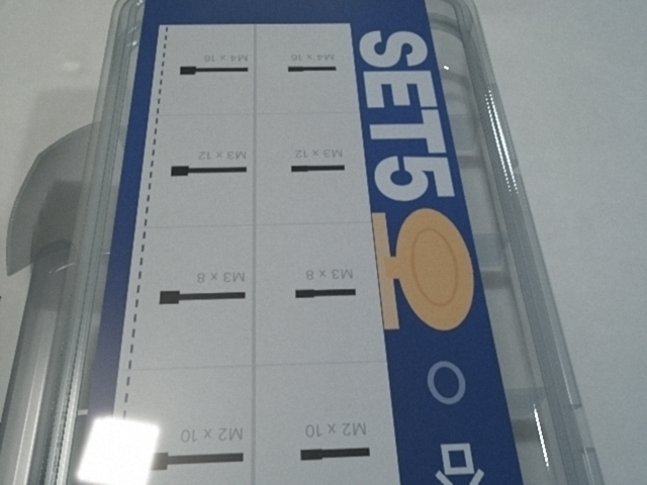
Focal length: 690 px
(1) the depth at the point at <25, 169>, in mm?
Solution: Approx. 132mm.
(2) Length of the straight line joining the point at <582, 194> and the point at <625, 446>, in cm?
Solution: Approx. 4.7cm.
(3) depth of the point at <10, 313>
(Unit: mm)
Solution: Approx. 115mm.
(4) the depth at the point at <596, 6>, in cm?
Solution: Approx. 15.8cm.
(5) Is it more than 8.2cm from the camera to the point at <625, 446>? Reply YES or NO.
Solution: YES.
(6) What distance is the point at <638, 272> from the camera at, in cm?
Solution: Approx. 12.0cm.
